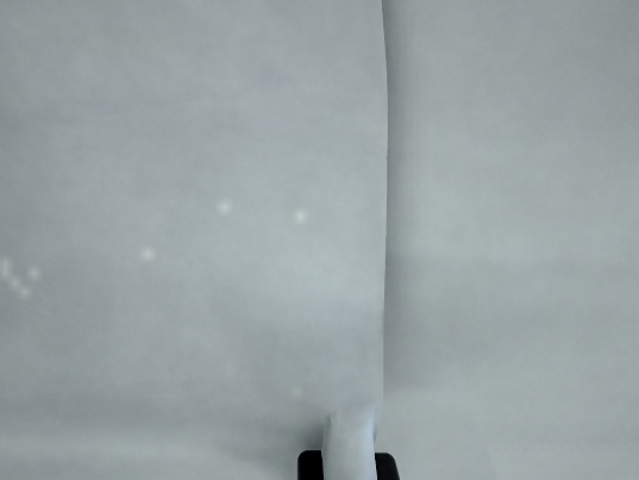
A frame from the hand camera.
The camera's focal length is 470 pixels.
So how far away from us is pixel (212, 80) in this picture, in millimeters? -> Approximately 58 mm.
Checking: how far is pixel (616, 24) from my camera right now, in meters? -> About 0.069 m from the camera.
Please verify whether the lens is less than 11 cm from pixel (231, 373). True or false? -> true
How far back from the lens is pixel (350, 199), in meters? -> About 0.070 m.
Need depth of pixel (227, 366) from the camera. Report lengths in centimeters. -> Estimated at 8.6 cm.
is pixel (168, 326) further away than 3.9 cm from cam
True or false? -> true
